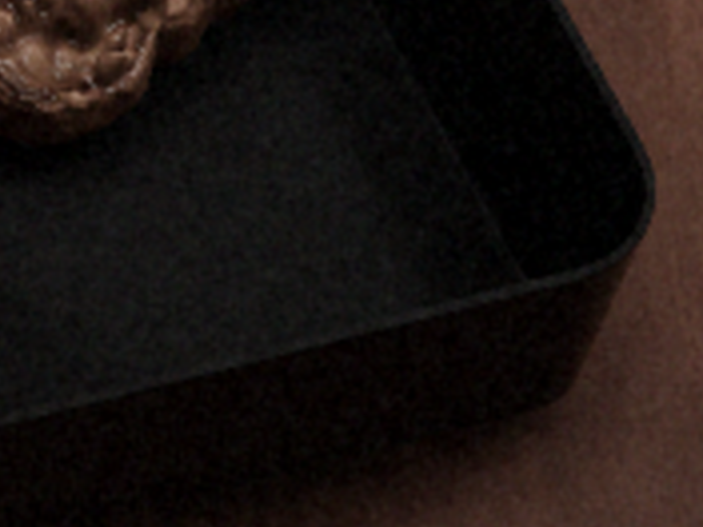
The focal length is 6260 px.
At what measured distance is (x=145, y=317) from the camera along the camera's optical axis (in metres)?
1.065

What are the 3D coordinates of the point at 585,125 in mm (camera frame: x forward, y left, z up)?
(1059, -39, 23)

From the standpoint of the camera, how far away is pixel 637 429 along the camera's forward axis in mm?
1067

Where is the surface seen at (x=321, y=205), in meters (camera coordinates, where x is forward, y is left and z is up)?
(1.086, 0.005, 0.010)

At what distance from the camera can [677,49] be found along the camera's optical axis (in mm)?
1126

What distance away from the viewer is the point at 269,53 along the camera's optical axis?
3.634 ft

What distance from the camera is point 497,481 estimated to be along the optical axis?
1056mm

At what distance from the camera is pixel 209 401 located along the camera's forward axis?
101.2 cm

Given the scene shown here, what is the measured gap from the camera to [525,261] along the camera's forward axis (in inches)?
42.58

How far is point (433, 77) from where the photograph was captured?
1.104 m
